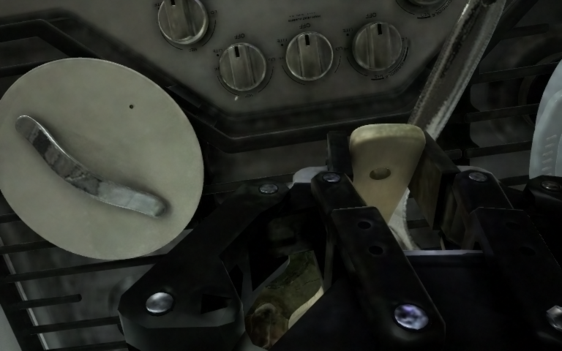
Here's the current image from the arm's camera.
I want to know how far the pot lid at pixel 86,191 is from the hob grate at pixel 6,288.
Options: 188mm | 273mm
Answer: 188mm
From this vantage point, how far off is the cream pot at pixel 443,80?
Options: 120mm | 262mm | 55mm
Answer: 262mm
How far from the camera would you say the point at 278,213 is?
Options: 62mm | 120mm
Answer: 120mm
Where along the depth axis is the stove knob at pixel 380,35, counting from the camera?
Options: 362mm | 762mm
Answer: 362mm
Say the depth of the pot lid at pixel 86,191.
Options: 231mm | 379mm | 141mm
Answer: 379mm
Do you think the hob grate at pixel 6,288 or the point at 405,268 is closer to the camera?
Options: the hob grate at pixel 6,288 | the point at 405,268
Answer: the point at 405,268
Guess how far the point at 517,254 is from the lens.
Options: 87mm | 177mm | 721mm | 357mm
Answer: 87mm
Which one is closer up, the point at 193,20 or the point at 554,270?
Options: the point at 554,270 | the point at 193,20
Answer: the point at 554,270
